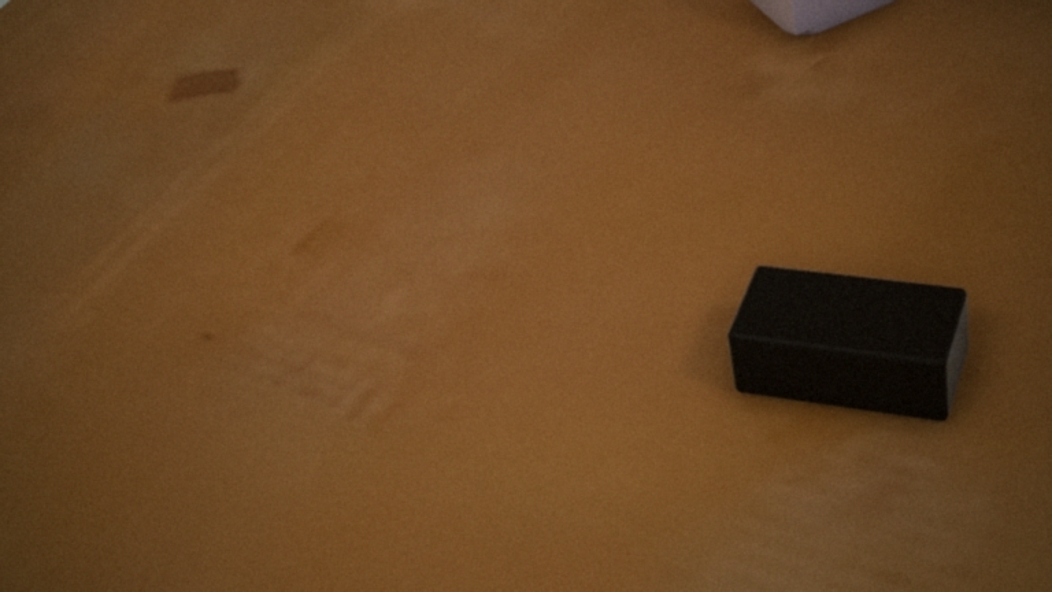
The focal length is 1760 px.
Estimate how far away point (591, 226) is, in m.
0.476
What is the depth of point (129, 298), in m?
0.489
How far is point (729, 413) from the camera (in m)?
0.414
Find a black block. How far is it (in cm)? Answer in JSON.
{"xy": [863, 366], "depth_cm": 39.5}
